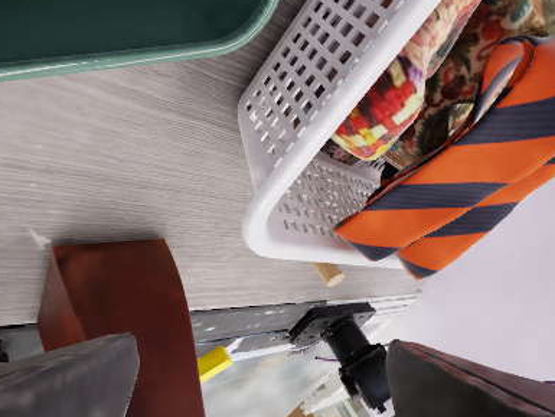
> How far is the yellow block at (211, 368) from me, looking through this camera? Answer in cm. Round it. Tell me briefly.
About 56 centimetres from the camera.
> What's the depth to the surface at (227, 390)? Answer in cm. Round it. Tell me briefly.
Depth: 73 centimetres.
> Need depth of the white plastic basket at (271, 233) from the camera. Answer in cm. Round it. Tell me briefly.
Estimated at 26 centimetres.
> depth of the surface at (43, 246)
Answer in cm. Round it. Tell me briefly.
That's 31 centimetres.
